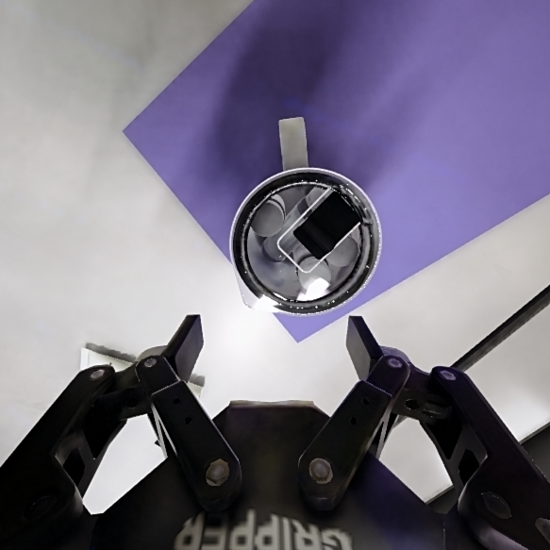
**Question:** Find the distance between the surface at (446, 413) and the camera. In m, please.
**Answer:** 0.102

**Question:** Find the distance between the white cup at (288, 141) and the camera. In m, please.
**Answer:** 0.141

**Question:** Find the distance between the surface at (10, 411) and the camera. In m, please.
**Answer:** 0.339

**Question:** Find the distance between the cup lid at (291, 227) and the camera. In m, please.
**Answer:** 0.149

